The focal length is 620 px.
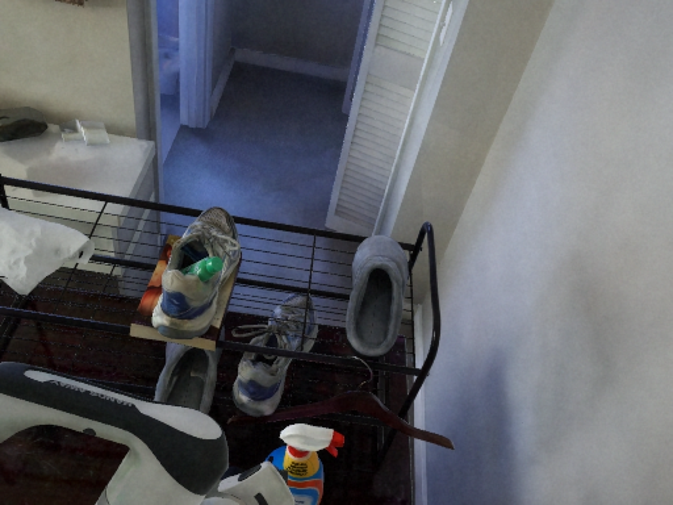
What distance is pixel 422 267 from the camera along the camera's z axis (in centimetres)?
231.6

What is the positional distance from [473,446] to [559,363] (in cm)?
49.2

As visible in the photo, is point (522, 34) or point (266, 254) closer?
point (522, 34)

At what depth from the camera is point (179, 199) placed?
2759mm

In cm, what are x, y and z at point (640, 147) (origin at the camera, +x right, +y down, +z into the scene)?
(51.3, -17.6, 104.5)

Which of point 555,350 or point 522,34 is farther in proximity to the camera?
point 522,34

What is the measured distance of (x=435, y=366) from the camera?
2.106m

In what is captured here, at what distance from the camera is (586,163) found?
1.236 meters

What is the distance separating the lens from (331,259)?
8.750ft

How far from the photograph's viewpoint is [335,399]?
104.5 centimetres

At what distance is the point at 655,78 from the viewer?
103.8cm

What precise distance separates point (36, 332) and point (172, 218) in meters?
1.411

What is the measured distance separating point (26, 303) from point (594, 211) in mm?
1183

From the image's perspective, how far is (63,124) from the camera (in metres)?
1.897

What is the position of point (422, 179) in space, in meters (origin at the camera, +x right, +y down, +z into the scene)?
(0.280, -0.237, 2.015)

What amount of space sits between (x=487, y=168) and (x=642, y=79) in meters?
0.837

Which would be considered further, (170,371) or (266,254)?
(266,254)
